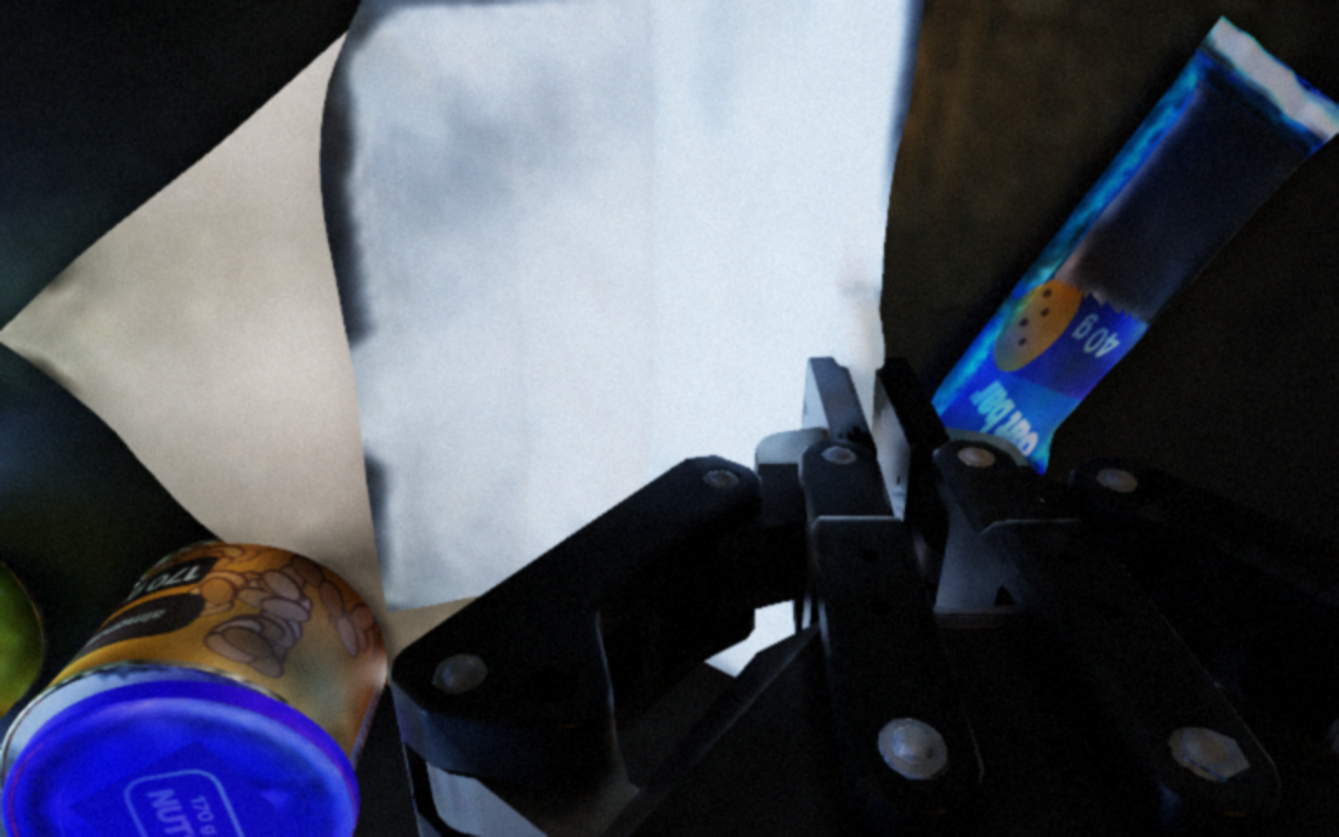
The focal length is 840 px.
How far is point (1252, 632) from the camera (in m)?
0.106
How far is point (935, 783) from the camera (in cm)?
7.0
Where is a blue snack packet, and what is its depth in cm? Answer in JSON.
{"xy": [1087, 276], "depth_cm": 24.3}
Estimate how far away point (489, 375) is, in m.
0.240
